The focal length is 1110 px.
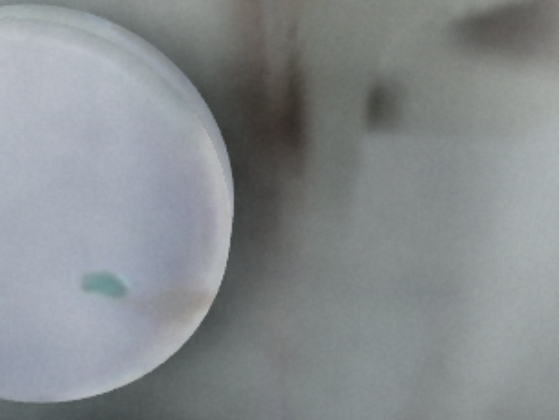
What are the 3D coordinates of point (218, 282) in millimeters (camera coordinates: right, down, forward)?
(-10, 12, 189)

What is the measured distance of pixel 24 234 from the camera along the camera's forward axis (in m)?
0.184

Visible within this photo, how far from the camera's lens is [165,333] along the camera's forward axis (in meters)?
0.190

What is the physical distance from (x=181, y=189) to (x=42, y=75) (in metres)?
0.029

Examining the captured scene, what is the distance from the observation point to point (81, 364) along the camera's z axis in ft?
0.630

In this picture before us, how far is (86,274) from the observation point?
0.186 m

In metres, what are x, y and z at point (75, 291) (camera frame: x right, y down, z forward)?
(-0.035, 0.014, 0.187)

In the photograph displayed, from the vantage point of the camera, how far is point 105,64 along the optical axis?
174 mm

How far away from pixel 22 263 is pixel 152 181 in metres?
0.027

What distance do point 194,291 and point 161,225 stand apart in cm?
1.3

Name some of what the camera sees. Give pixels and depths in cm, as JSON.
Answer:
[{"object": "white jar lid", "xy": [0, 147], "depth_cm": 17.9}]

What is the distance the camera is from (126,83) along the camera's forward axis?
17.5 centimetres

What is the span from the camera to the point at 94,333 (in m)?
0.190

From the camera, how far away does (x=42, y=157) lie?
0.179 m

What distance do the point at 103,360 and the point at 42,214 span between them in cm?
2.8
